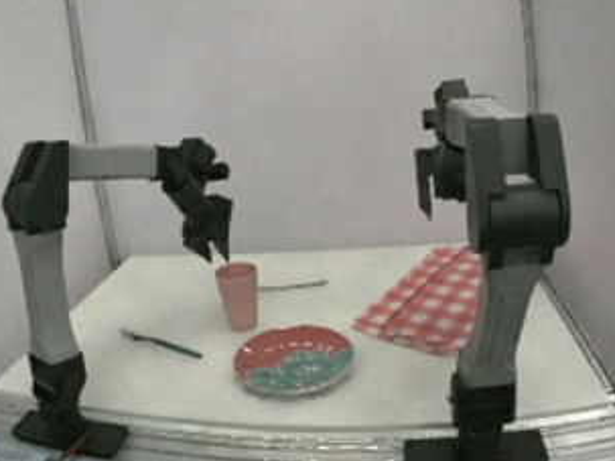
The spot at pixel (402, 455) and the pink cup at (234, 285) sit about 47 cm from each other.
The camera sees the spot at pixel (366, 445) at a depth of 70 cm.
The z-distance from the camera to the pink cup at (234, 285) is 98 cm.
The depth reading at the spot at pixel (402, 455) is 67 cm.
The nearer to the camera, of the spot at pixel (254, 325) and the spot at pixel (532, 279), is the spot at pixel (532, 279).
